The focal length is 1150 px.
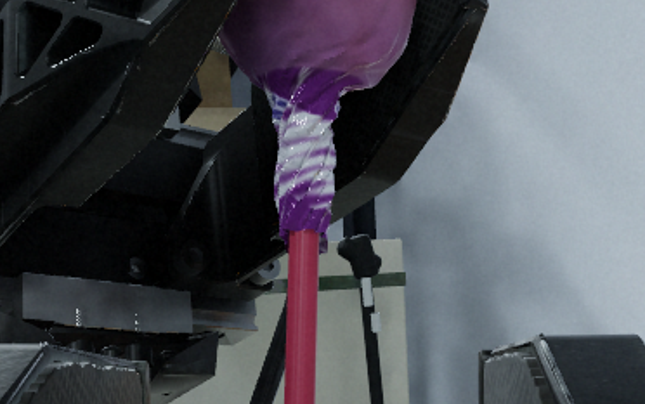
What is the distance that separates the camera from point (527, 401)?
74 mm

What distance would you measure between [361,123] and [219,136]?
2.02 inches

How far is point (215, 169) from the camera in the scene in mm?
202

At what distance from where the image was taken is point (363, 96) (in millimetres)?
160

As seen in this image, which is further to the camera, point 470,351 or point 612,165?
point 470,351

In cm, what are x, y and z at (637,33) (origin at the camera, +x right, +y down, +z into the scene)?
(33.0, -17.7, 119.2)

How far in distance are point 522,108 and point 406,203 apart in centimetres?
34.4

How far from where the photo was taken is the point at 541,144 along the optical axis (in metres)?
1.363

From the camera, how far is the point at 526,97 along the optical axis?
139.2cm

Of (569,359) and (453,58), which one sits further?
(453,58)

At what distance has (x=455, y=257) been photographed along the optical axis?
5.140ft

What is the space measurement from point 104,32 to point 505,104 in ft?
4.359

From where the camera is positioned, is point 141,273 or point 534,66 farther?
point 534,66

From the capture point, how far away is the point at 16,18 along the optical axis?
0.150m

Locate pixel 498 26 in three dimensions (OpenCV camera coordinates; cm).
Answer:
(22.3, -22.2, 144.9)

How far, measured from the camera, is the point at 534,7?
1370mm

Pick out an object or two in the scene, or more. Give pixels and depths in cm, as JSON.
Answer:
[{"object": "purple lollipop", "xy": [314, 26], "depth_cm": 13.7}]
